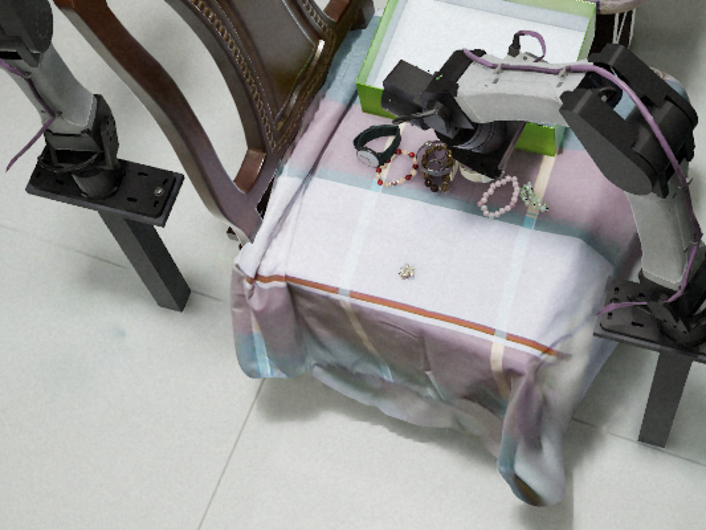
is the camera less than 2.6 m away from the surface at <322, 270> Yes.
Where along the depth axis is the black watch at <362, 151>, counting from the camera, in meters? Number only. 1.73
Distance from the surface at <322, 270> to the surface at <126, 383>, in meters? Number only. 0.56
Check which of the surface at <698, 159> and the surface at <265, 213> is farther from the camera. surface at <698, 159>
